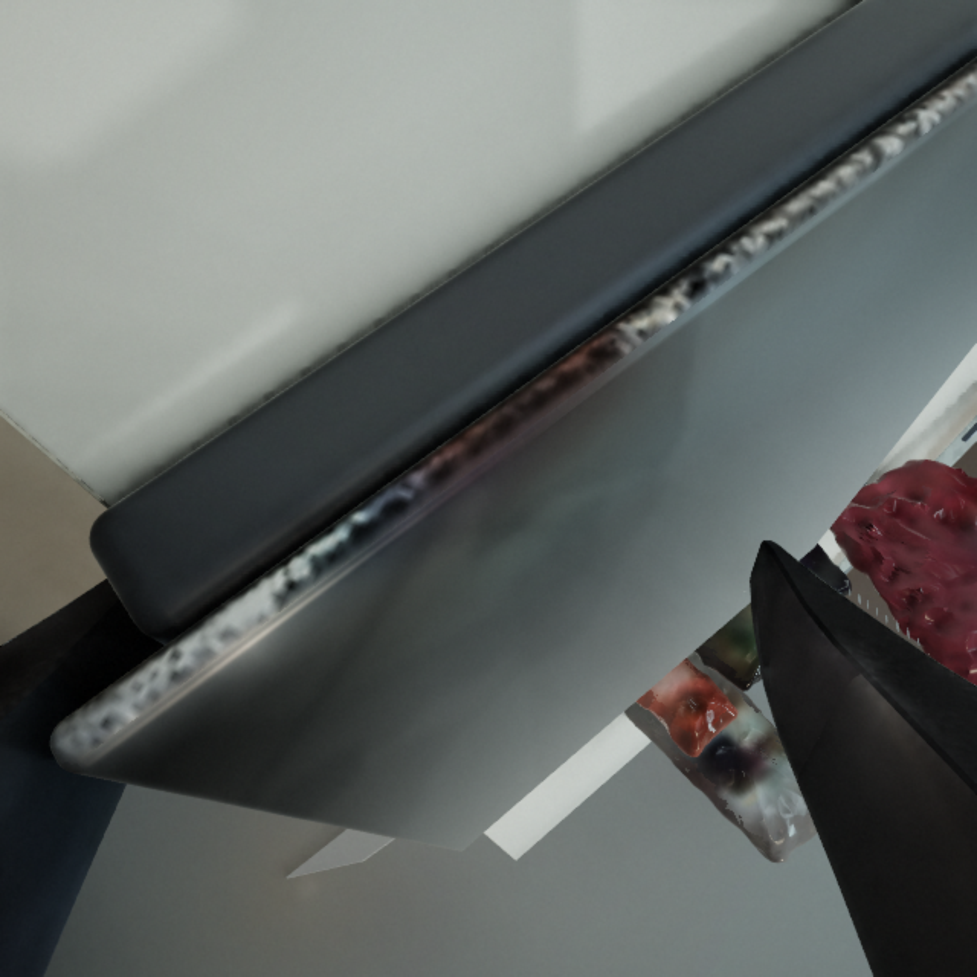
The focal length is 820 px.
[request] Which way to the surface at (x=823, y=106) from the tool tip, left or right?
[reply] right
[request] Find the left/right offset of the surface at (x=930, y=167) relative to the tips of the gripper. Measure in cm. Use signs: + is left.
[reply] -6.6
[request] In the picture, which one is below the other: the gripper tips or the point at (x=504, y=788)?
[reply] The point at (x=504, y=788)
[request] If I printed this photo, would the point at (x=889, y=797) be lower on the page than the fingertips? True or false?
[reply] True
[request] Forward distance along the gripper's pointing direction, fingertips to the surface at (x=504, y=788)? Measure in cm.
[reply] 7.0
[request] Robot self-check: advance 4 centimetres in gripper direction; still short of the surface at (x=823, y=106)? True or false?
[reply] False
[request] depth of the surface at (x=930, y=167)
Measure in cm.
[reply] 11.4
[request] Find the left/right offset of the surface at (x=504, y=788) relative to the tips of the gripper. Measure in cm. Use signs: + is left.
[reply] -1.0
